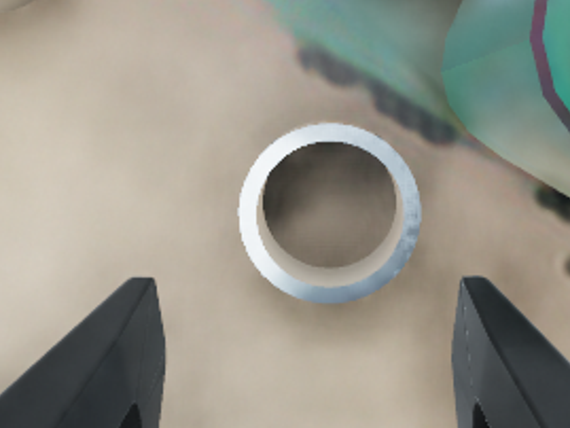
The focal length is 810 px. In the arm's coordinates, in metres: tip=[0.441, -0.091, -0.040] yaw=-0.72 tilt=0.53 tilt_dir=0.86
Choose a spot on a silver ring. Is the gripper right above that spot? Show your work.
Silver ring: pixel (346, 282)
Where the gripper would land: (312, 285)
Error right in the picture ≈ 0.005 m
Error up in the picture ≈ 0.003 m
Picture right, in the arm's axes = (cos(yaw), sin(yaw)) = (cos(-0.72), sin(-0.72)) = (0.752, -0.659)
Picture up, in the arm's axes = (-sin(yaw), cos(yaw)) = (0.659, 0.752)
Move = error right × picture right + error up × picture up = 0.005 × (0.752, -0.659) + 0.003 × (0.659, 0.752) = (0.006, -0.001) m
Target = tip + move = (0.441, -0.091) + (0.006, -0.001) = (0.447, -0.092) m
Distance to move = √(0.006² + (-0.001)²) = 0.006 m
Lined up (within 0.02 m)? 0.006 < 0.02, so yes
